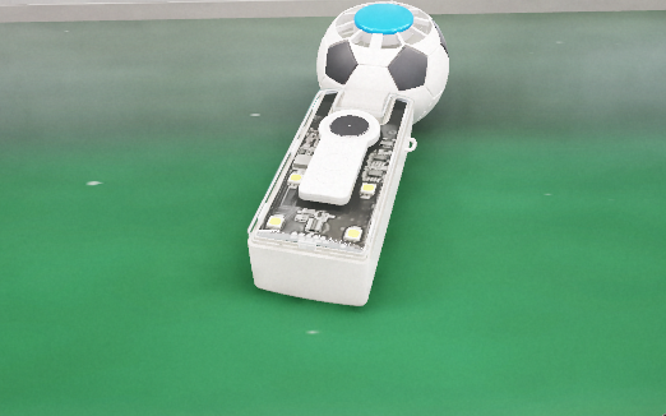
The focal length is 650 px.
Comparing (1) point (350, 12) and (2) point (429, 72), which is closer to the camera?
(2) point (429, 72)

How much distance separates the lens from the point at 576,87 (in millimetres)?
371

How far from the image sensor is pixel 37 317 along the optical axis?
22.7 cm

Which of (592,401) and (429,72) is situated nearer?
(592,401)

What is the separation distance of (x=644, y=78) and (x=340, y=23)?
0.612ft

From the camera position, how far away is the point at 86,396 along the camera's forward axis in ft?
0.659

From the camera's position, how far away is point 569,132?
0.331 metres

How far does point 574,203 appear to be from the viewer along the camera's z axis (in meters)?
0.282

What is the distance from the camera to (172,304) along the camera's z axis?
0.763 ft

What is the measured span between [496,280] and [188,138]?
16.8 centimetres

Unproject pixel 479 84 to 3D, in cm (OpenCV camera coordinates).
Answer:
(8.3, -7.0, 37.3)

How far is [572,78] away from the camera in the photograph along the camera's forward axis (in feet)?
1.247

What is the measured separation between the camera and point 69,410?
19.7 centimetres

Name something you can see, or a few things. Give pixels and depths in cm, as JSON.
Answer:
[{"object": "electronic gadget", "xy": [329, 216], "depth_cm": 22.1}]

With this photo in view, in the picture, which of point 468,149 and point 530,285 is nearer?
point 530,285

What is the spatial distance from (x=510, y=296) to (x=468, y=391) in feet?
0.154

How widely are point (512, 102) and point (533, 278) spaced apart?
14.1cm

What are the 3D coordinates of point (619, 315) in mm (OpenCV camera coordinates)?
(99, 37, 229)
